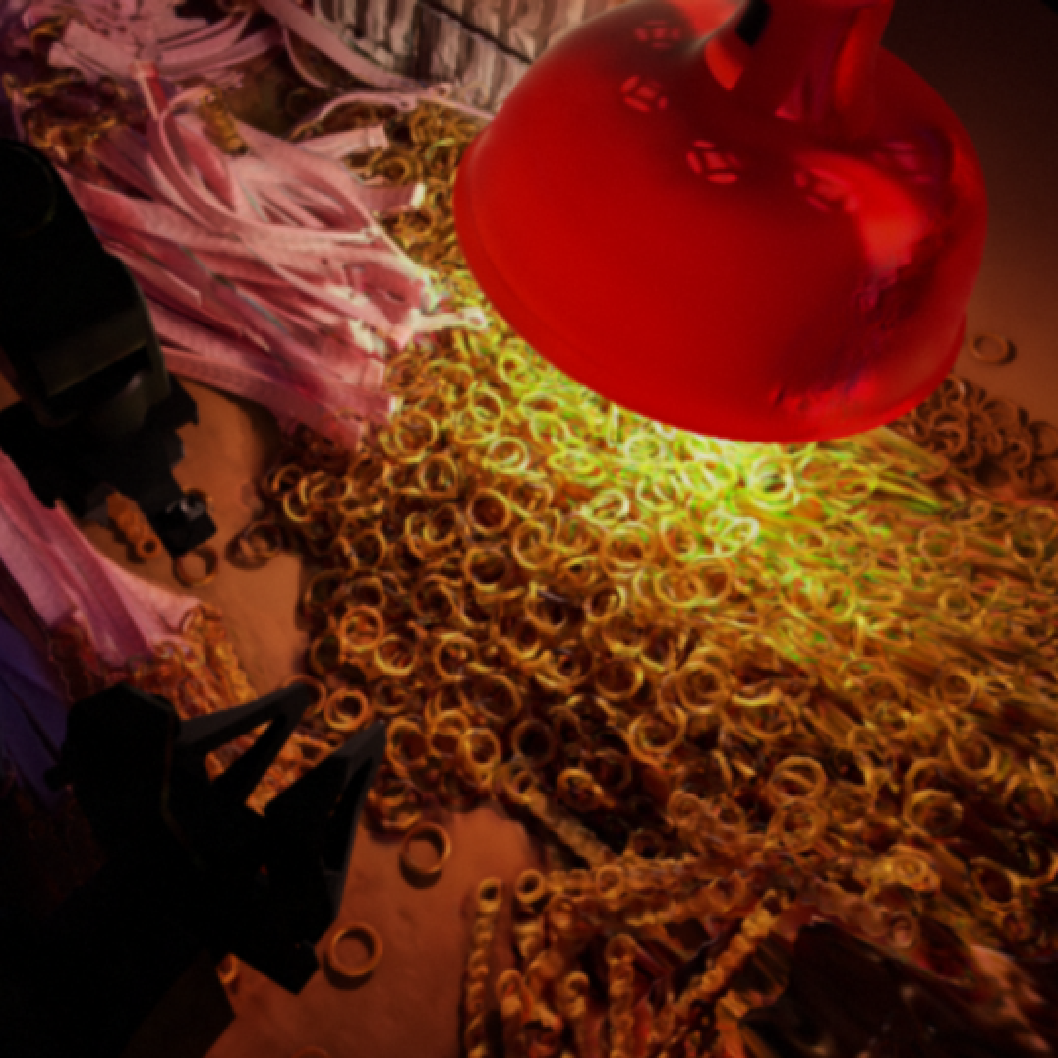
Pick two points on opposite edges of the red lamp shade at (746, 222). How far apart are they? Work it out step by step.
True span ≈ 25.1 cm
Endpoints: (454, 222), (987, 222)
Span in the image = 987 − 454 = 533 px
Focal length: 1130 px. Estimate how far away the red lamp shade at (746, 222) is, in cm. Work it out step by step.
Depth = focal length × true span ÷ span in the image = 1130 × 25.1 ÷ 533 = 53.2 cm
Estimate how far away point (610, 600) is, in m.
0.654
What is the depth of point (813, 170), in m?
0.507
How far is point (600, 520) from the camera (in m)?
0.670
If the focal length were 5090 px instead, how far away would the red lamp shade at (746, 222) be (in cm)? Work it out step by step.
Depth = focal length × true span ÷ span in the image = 5090 × 25.1 ÷ 533 = 239.7 cm
